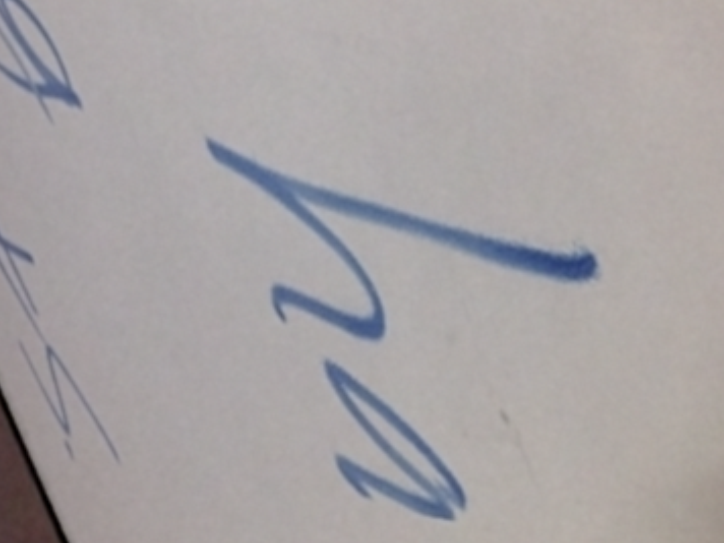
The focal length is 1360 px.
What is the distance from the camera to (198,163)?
167mm

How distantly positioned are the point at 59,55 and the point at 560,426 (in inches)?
4.23

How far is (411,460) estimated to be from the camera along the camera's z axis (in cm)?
14.6

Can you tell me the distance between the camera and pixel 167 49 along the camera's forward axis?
0.161 metres

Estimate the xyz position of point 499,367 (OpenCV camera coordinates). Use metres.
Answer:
(0.012, 0.009, 0.122)

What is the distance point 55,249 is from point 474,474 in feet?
0.402

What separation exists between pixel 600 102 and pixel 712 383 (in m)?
0.022

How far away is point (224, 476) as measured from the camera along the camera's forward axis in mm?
205

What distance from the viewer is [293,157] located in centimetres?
14.3

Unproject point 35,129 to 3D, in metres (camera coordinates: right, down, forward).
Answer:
(-0.051, -0.022, 0.220)

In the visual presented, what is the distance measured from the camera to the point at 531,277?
112mm

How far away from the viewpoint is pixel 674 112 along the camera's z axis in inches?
3.53

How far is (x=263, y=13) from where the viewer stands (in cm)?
13.6

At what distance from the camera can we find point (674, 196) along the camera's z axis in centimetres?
9.3

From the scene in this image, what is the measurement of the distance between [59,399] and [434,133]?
17.8 cm

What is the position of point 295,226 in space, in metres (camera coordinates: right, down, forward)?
(-0.007, -0.005, 0.149)

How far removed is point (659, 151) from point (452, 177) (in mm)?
28
